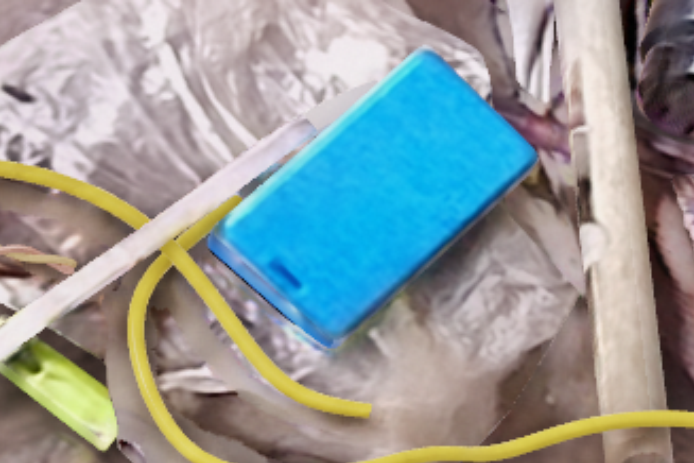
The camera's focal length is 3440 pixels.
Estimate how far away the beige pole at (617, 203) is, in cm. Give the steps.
Actual span ≈ 3.0 cm
Opposite edges: (577, 208), (642, 201)
Span in pixels = √((642 - 577)² + (208 - 201)²) = 65 px
Depth = focal length × actual span / span in pixels = 3440 × 3.0 / 65 = 158.8 cm
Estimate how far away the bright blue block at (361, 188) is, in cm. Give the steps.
Actual span ≈ 7.7 cm
Opposite edges: (316, 137), (429, 265)
Span in pixels = √((429 - 316)² + (265 - 137)²) = 171 px
Depth = focal length × actual span / span in pixels = 3440 × 7.7 / 171 = 154.9 cm
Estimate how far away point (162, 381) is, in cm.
148.2
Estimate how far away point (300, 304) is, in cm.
150.0
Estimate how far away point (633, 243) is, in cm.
154.6
